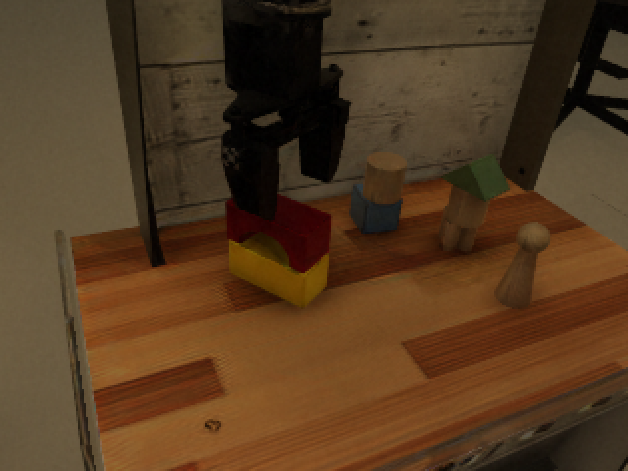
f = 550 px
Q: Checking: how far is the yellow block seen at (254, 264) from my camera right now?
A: 354 mm
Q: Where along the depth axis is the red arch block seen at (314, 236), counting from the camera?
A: 326 mm
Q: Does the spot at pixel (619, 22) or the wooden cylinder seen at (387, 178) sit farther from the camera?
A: the spot at pixel (619, 22)
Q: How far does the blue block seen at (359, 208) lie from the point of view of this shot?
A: 419 mm
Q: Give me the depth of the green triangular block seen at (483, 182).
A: 367 mm
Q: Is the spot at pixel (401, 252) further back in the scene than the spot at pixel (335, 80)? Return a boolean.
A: true
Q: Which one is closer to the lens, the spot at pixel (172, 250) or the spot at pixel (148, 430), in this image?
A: the spot at pixel (148, 430)
